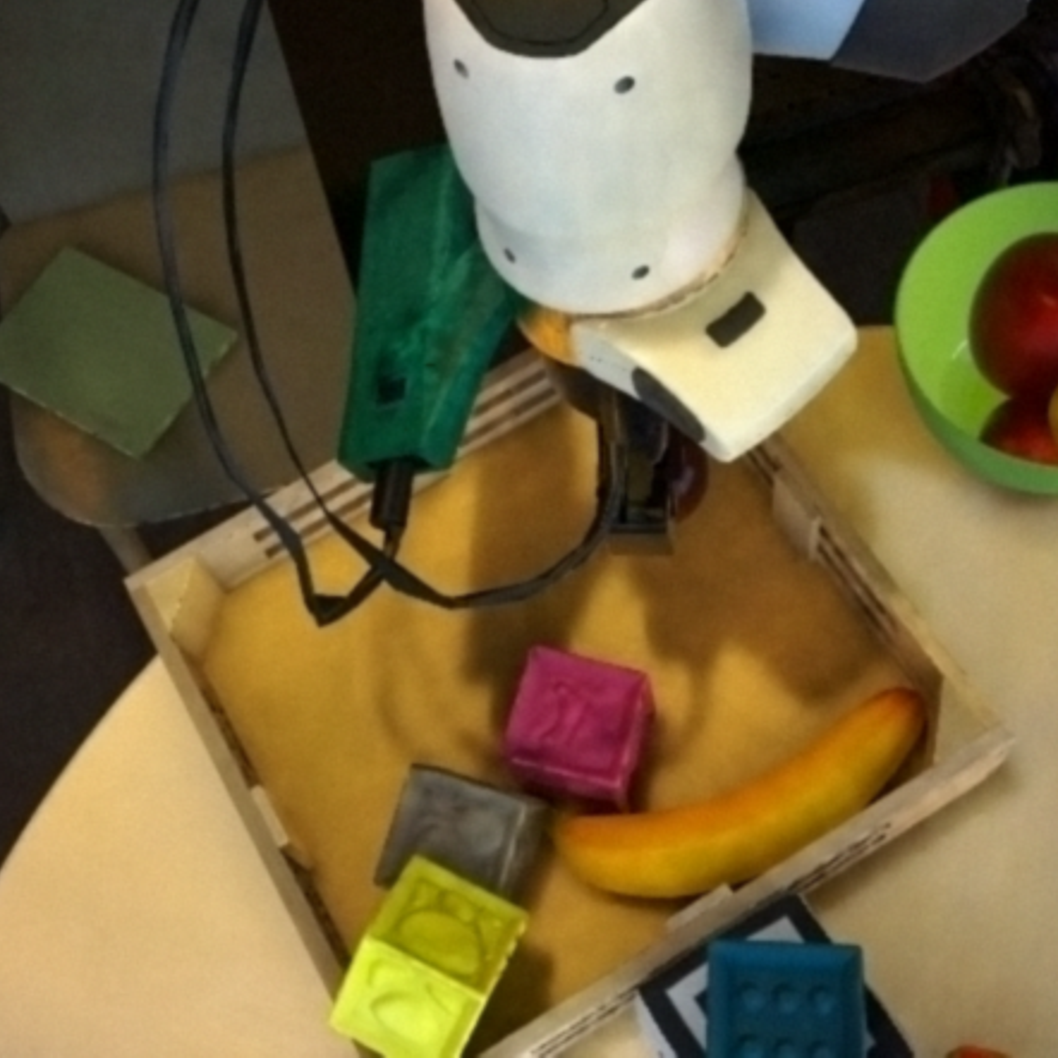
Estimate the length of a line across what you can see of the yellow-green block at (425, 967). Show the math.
Physical size ≈ 5.2 cm
Edge pixels: (364, 936), (487, 999)
Apparent size = √((487 - 364)² + (999 - 936)²) = 138 px
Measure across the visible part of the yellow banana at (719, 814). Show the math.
Physical size ≈ 15.3 cm
Edge pixels: (567, 862), (904, 757)
Apparent size = √((904 - 567)² + (862 - 757)²) = 353 px
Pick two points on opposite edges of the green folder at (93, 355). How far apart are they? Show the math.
Physical size ≈ 17.2 cm
Edge pixels: (59, 415), (136, 280)
Apparent size = √((136 - 59)² + (415 - 280)²) = 155 px
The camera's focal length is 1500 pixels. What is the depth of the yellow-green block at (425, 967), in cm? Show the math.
Distance from the camera = focal length · physical size / apparent size = 1500 · 5.2 / 138 = 56.5 cm
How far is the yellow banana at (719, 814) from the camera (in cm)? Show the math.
Distance from the camera = focal length · physical size / apparent size = 1500 · 15.3 / 353 = 65.0 cm
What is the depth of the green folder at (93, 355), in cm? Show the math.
Distance from the camera = focal length · physical size / apparent size = 1500 · 17.2 / 155 = 166.5 cm
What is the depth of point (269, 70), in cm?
159.7
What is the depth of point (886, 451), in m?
0.749
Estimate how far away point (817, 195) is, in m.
0.865
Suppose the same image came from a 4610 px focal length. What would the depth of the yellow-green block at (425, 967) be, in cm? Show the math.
Distance from the camera = focal length · physical size / apparent size = 4610 · 5.2 / 138 = 173.7 cm
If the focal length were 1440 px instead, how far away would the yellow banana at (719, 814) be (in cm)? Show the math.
Distance from the camera = focal length · physical size / apparent size = 1440 · 15.3 / 353 = 62.4 cm
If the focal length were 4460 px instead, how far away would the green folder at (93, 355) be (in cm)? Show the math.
Distance from the camera = focal length · physical size / apparent size = 4460 · 17.2 / 155 = 494.9 cm
